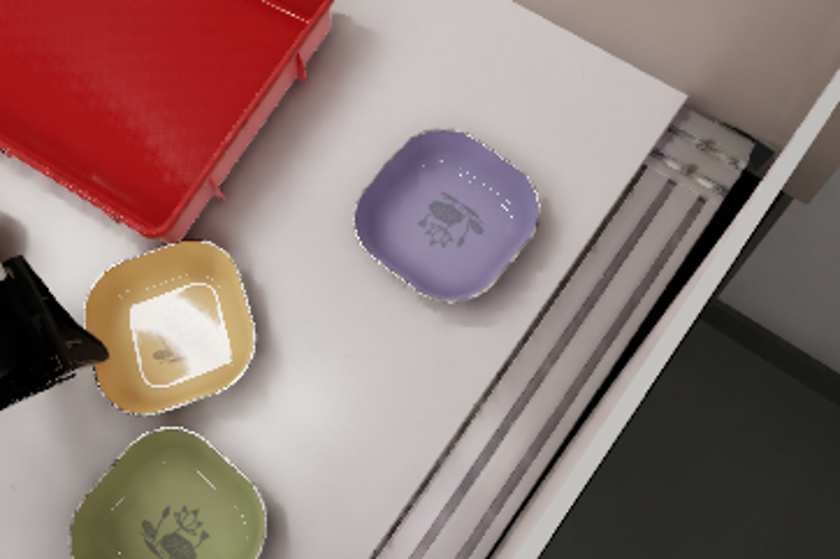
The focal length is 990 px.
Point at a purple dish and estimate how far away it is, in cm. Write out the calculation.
Location: (474, 223)
Opposite edges: (385, 164), (509, 264)
Span in the image = √((509 - 385)² + (264 - 164)²) = 159 px
Real span ≈ 14.2 cm
Depth = focal length · real span / span in the image = 990 · 14.2 / 159 = 88.4 cm
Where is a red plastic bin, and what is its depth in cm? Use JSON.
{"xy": [31, 17], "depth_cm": 102.7}
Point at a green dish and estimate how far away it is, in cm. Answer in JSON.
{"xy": [163, 511], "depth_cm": 82.8}
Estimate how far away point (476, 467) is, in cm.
83.3
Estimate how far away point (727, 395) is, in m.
1.551
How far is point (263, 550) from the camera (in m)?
0.808
